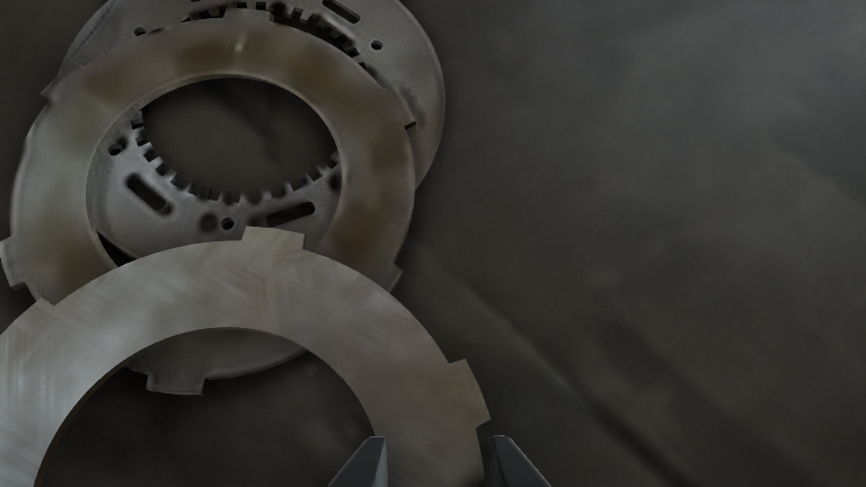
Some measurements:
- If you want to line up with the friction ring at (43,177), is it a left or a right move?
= left
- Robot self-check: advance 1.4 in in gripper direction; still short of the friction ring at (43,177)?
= yes
